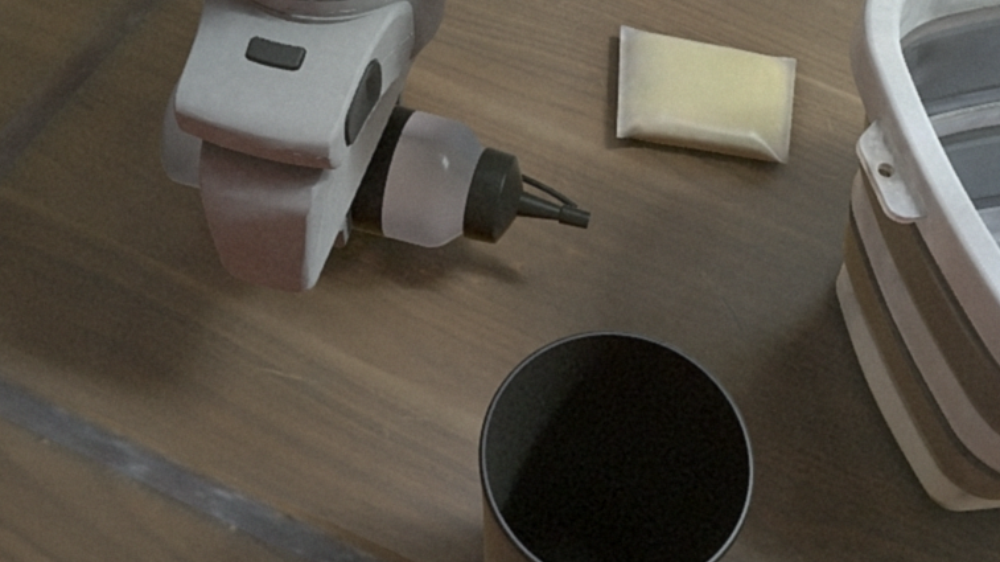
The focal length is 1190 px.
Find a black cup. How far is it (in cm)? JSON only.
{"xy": [585, 460], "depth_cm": 49.0}
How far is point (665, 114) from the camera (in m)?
0.654
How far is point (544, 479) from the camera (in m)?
0.499
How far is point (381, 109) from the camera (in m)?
0.527
